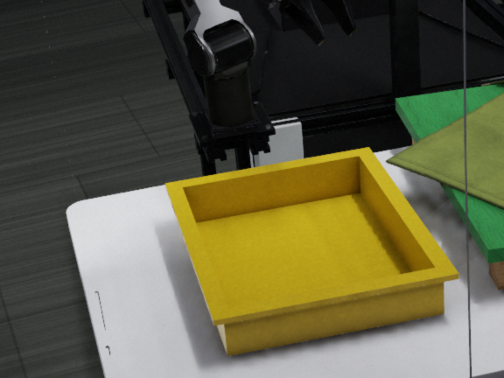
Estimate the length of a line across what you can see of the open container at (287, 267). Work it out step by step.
Real size ≈ 30.3 cm
Edge pixels: (194, 270), (424, 225)
Apparent size = √((424 - 194)² + (270 - 225)²) = 234 px
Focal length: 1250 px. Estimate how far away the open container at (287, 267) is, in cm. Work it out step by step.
Depth = focal length × real size / apparent size = 1250 × 30.3 / 234 = 161.9 cm
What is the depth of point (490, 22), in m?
2.379
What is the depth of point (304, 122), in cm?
211.7
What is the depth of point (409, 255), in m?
1.625
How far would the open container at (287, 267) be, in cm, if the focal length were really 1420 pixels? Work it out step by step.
Depth = focal length × real size / apparent size = 1420 × 30.3 / 234 = 183.9 cm
